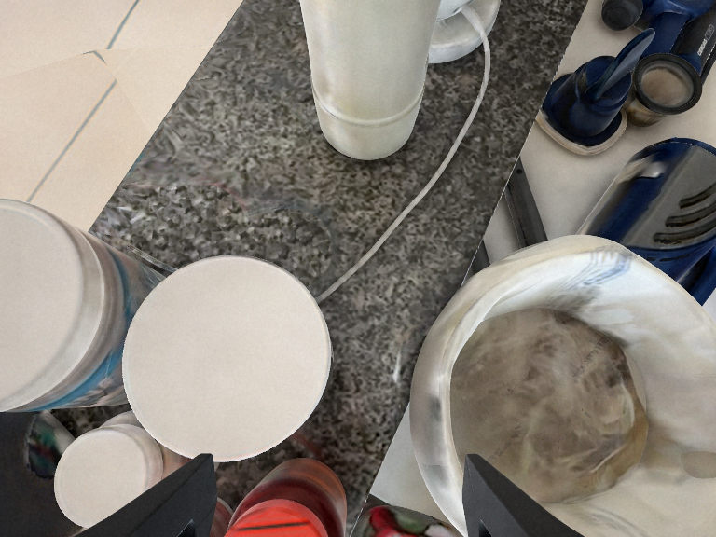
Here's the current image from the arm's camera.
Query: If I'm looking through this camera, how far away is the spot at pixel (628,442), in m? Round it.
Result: 0.33
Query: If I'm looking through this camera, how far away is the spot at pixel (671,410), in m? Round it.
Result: 0.31
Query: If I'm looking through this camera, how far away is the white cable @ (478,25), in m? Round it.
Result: 0.33
